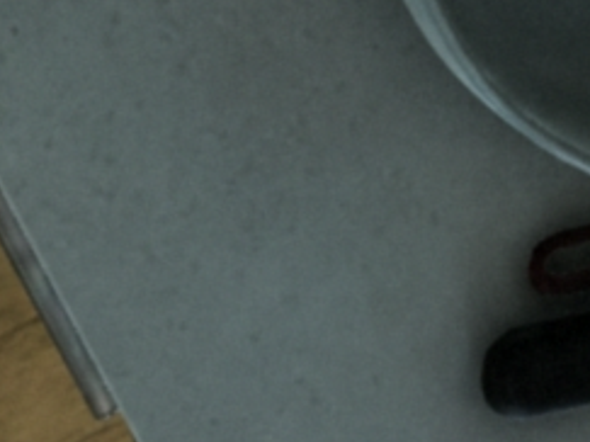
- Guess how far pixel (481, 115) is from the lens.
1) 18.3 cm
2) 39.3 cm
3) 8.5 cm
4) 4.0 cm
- 2)
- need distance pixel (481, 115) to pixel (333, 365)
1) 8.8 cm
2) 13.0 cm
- 1)
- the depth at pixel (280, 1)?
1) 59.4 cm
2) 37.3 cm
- 2)
